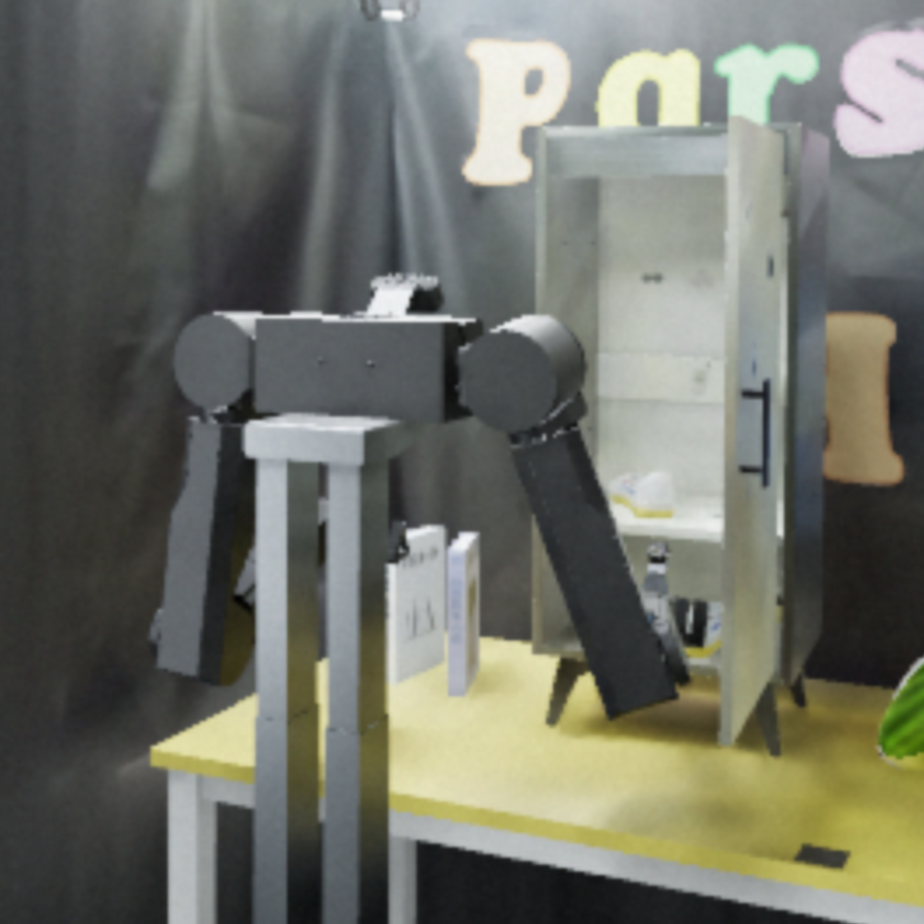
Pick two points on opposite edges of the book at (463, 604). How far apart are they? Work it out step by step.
Actual size ≈ 26.7 cm
Edges: (463, 535), (463, 695)
Apparent size = 695 − 535 = 160 px
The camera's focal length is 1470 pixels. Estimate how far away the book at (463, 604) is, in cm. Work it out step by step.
Distance from the camera = focal length × actual size ÷ apparent size = 1470 × 26.7 ÷ 160 = 245.3 cm
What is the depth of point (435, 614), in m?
2.658
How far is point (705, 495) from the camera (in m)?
2.506
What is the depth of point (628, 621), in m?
1.668
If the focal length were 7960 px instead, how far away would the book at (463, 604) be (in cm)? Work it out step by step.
Distance from the camera = focal length × actual size ÷ apparent size = 7960 × 26.7 ÷ 160 = 1328.3 cm
